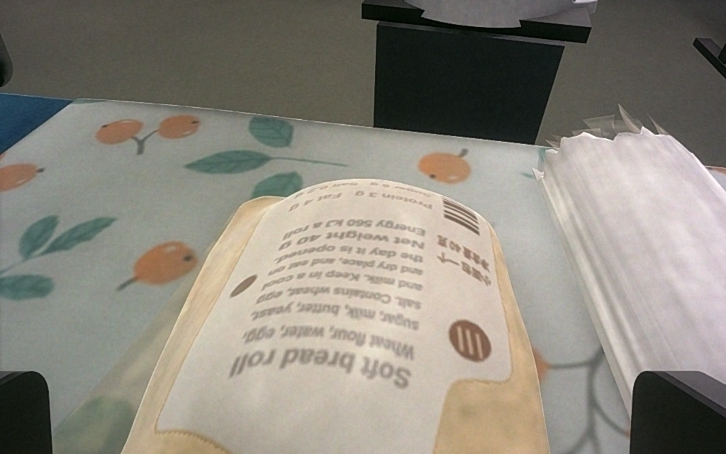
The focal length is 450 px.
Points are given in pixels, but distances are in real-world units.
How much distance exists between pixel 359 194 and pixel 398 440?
5.5 cm

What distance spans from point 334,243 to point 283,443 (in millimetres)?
40

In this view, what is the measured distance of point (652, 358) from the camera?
0.344 ft

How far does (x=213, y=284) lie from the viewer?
0.382 feet

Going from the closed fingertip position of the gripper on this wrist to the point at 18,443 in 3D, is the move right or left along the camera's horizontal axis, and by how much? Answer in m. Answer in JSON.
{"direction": "left", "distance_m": 0.043}

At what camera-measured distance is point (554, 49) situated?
0.329 meters

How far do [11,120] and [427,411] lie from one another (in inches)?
10.34

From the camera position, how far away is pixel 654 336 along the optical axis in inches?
4.22

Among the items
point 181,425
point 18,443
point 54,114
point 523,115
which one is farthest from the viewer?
point 523,115

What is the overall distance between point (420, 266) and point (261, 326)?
0.034m

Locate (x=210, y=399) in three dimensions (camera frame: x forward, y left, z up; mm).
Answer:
(82, 28, -31)

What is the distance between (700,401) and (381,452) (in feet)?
0.151

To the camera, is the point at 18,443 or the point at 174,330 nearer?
the point at 18,443

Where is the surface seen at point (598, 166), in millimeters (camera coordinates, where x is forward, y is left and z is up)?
(152, -79, 20)

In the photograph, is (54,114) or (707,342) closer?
(707,342)

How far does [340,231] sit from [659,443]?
0.066 m

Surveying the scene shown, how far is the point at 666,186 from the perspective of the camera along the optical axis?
13.9 cm

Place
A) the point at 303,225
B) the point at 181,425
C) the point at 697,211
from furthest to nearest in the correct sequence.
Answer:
the point at 697,211 → the point at 303,225 → the point at 181,425

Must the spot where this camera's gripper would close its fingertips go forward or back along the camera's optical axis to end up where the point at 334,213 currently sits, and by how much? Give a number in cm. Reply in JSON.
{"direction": "forward", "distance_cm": 3.2}

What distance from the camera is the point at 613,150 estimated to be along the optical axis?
156 mm

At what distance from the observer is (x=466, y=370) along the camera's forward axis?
0.082 metres

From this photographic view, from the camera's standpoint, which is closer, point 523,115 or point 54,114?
point 54,114

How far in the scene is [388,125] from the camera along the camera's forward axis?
0.408m

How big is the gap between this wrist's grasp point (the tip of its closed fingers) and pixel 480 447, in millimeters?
25

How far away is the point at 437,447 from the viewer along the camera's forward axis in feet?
0.251

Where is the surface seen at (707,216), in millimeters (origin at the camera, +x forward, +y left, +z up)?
(128, -97, 3)

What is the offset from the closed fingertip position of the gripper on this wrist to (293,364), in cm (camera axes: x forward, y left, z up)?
(0.7, 0.9, 0.6)
